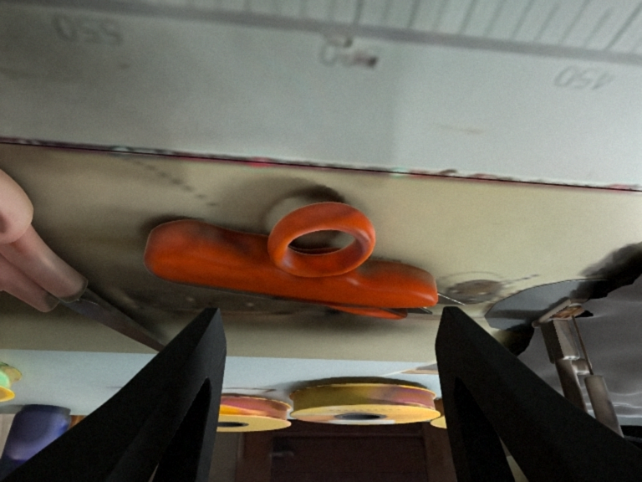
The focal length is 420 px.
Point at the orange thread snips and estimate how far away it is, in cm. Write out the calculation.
Pixel: (281, 280)
Endpoints: (155, 227), (427, 271)
Size in the image = sqrt((427 - 155)^2 + (271 - 227)^2) = 276 px
Actual size ≈ 9.7 cm
Distance = focal length * actual size / size in the image = 420 * 9.7 / 276 = 14.8 cm
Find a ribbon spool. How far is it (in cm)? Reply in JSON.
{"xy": [251, 413], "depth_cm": 35.4}
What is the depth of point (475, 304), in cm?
19.0
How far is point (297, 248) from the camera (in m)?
0.146
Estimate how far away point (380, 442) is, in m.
1.825
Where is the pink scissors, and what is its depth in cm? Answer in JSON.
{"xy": [22, 257], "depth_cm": 13.3}
